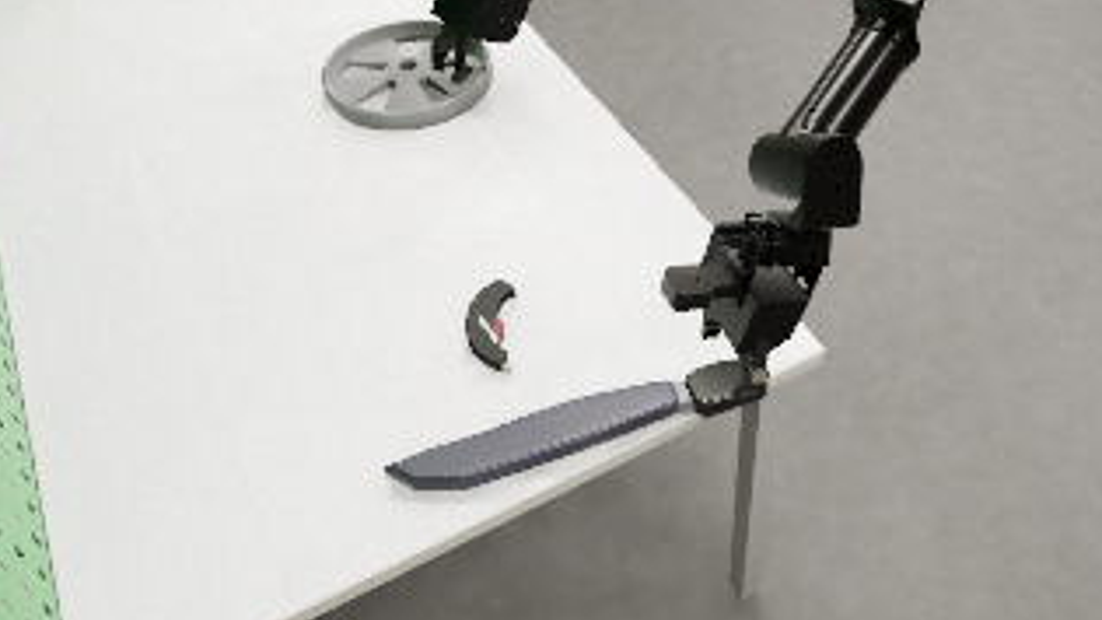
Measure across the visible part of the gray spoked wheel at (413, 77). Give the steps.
Physical span ~ 29.9 cm
Edges: (322, 77), (492, 77)
Span in the image = 492 - 322 = 170 px
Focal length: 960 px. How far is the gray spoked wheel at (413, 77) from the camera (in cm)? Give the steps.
Distance from the camera = focal length * physical span / span in the image = 960 * 29.9 / 170 = 168.8 cm
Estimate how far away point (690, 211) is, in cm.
148.5
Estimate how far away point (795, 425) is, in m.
2.088
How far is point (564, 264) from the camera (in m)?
1.405
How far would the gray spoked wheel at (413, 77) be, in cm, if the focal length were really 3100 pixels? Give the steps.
Distance from the camera = focal length * physical span / span in the image = 3100 * 29.9 / 170 = 545.2 cm
